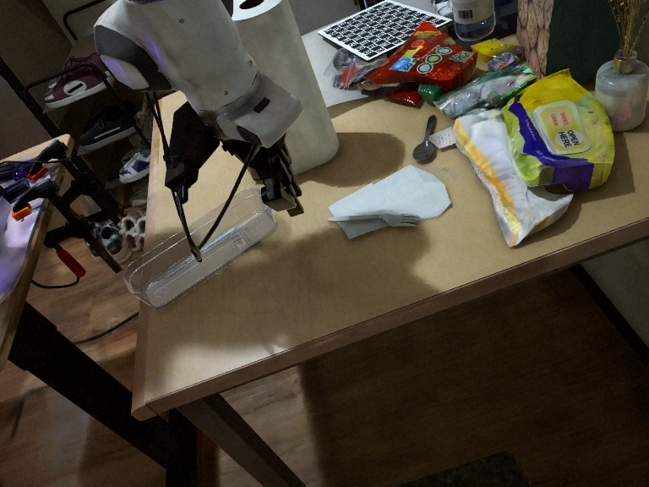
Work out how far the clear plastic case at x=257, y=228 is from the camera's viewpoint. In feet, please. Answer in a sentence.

Looking through the camera, the clear plastic case at x=257, y=228 is about 2.6ft away.

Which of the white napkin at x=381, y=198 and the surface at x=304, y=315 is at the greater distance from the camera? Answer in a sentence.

Seen from the camera, of the white napkin at x=381, y=198 and the surface at x=304, y=315 the further one is the white napkin at x=381, y=198.

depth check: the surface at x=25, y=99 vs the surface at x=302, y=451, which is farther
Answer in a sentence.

Of the surface at x=25, y=99 and the surface at x=302, y=451, the more remote from the camera is the surface at x=25, y=99.

